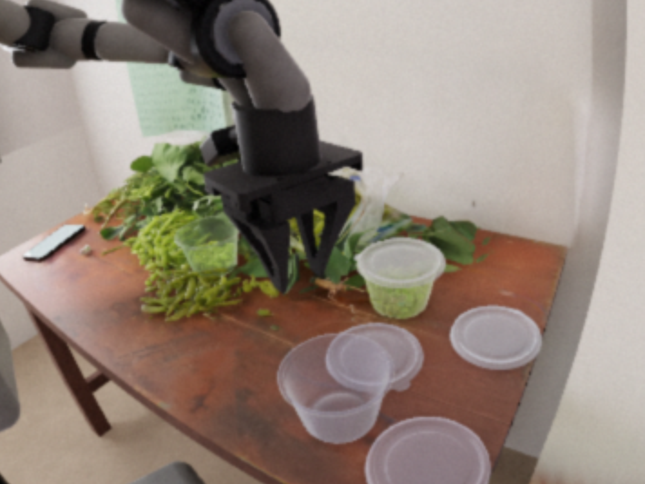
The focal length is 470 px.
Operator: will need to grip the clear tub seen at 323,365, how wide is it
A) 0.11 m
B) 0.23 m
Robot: A)
